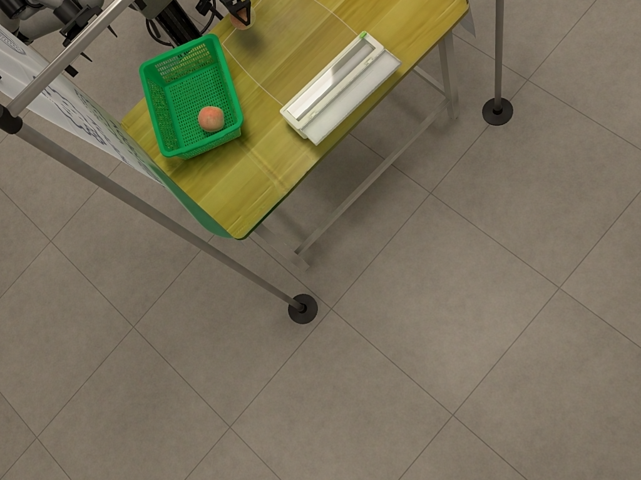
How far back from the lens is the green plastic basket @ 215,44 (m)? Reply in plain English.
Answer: Depth: 2.03 m.
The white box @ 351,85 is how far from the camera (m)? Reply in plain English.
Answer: About 1.92 m from the camera.
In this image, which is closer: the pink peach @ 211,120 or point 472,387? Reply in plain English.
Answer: That would be the pink peach @ 211,120.
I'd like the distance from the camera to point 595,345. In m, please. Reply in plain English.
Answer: Roughly 2.33 m from the viewpoint.
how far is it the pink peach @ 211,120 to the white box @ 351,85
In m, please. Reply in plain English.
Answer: It's about 0.43 m.
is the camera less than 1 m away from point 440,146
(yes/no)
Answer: no
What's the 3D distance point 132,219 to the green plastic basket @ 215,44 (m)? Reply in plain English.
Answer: About 1.14 m.
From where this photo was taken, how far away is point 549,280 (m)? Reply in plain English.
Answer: 2.43 m, roughly.
